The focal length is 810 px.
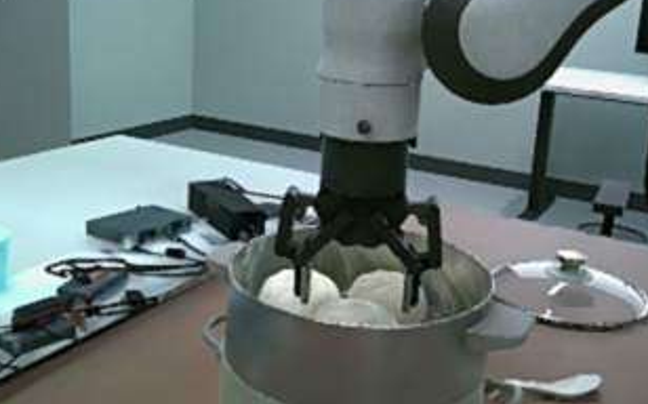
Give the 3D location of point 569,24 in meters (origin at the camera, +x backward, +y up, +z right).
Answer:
(-0.541, 0.120, 0.166)

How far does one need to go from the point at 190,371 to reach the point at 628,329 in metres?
0.61

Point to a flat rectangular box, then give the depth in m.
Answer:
(131, 228), 1.339 m

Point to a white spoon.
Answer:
[579, 381]

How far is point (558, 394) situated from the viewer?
940 mm

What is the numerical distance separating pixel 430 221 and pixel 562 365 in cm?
43.6

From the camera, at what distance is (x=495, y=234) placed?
1.50 m

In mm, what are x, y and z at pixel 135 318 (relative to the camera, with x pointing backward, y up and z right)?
(-1096, -155, -250)

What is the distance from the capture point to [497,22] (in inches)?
20.89

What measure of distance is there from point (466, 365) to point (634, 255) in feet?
2.89

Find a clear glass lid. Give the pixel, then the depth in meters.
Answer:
(585, 301), 1.146 meters

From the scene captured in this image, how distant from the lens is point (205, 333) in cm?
79.2

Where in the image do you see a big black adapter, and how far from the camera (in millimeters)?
(238, 215), 1377 millimeters

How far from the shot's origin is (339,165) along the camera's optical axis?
26.35 inches

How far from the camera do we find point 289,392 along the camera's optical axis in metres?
0.65

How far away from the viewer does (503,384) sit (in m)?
0.73

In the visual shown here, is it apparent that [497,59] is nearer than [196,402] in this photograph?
Yes

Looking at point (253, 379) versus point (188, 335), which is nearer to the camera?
point (253, 379)

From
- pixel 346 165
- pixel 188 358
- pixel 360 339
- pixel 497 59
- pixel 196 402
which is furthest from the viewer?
pixel 188 358

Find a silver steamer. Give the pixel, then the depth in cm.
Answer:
(333, 373), 63.4 cm

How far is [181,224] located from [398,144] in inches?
31.39

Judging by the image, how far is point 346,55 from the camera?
639mm
